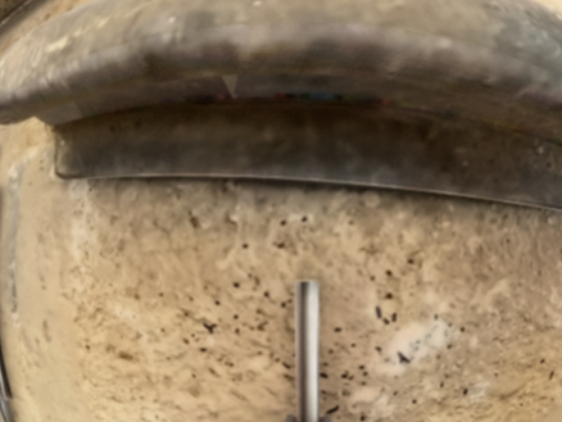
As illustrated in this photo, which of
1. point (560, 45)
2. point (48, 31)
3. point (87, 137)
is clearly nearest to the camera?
point (560, 45)

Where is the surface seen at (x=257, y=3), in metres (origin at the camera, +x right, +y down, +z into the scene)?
(-0.010, -0.070, 0.084)

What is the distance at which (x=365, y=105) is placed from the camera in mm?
149

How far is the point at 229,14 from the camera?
0.281 ft

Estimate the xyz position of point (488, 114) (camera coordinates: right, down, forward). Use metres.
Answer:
(0.113, -0.056, 0.130)

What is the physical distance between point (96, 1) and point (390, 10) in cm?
13.9

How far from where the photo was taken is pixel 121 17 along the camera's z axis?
94mm

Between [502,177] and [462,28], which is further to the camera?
[502,177]

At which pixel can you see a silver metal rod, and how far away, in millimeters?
(309,339), 136 millimeters

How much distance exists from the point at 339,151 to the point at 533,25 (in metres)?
0.118

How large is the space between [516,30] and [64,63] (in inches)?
7.43

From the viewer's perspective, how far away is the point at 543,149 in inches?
5.23

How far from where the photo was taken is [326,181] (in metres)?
0.172

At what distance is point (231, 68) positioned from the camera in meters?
0.107

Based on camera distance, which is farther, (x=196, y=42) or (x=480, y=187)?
(x=480, y=187)

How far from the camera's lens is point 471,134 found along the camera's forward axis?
143mm

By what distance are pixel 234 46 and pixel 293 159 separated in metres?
0.082

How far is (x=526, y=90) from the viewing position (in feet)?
0.260

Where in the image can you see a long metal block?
[229, 82]
